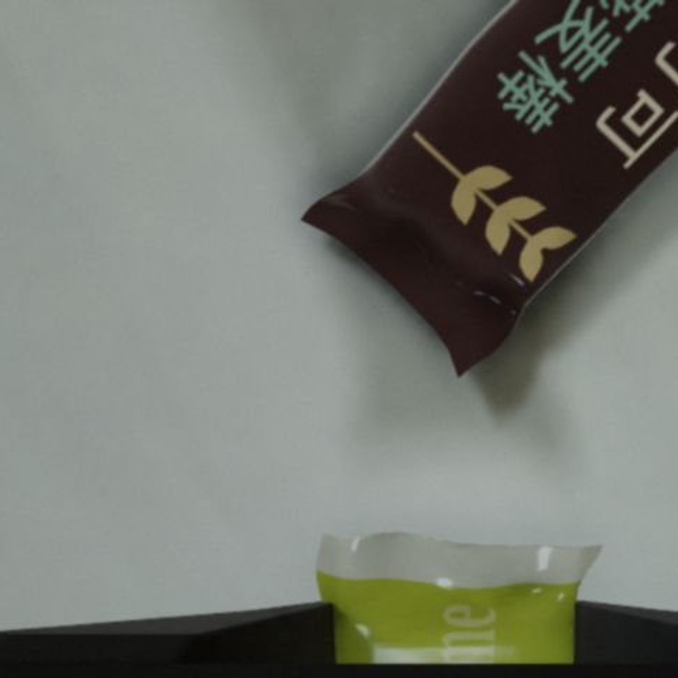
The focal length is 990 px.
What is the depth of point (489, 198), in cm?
15.4
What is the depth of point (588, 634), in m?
0.132
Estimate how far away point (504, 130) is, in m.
0.151
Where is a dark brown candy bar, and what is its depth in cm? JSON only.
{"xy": [562, 102], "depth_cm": 14.9}
